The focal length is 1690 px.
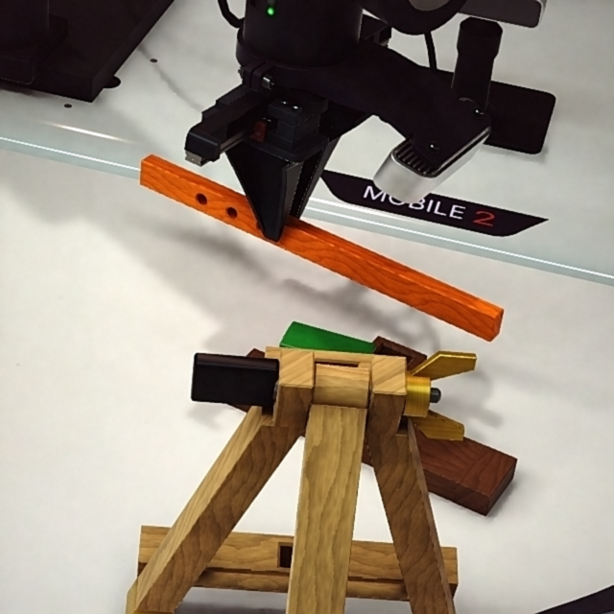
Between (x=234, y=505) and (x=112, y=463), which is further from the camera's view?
(x=112, y=463)

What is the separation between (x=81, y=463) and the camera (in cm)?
81.1

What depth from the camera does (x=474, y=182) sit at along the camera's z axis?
1.063 meters

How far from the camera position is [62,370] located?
0.868 metres

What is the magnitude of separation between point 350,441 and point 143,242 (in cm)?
40.5

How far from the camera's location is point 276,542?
721 millimetres

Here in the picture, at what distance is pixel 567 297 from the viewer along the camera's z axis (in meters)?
0.972

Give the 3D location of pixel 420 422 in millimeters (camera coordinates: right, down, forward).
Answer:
(40, 41, 601)

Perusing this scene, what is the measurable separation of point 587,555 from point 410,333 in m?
0.183

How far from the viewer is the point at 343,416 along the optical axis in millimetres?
591

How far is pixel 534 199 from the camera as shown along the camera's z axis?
1055mm

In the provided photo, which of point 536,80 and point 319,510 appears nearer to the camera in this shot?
point 319,510

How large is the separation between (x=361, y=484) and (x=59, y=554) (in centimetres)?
15.2

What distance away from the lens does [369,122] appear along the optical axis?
1.113 m

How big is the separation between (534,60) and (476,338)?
35.0 centimetres

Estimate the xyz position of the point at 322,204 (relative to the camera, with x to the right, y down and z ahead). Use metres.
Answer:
(0.010, -0.063, 1.034)

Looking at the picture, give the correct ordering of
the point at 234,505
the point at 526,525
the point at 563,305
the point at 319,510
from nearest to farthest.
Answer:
1. the point at 319,510
2. the point at 234,505
3. the point at 526,525
4. the point at 563,305

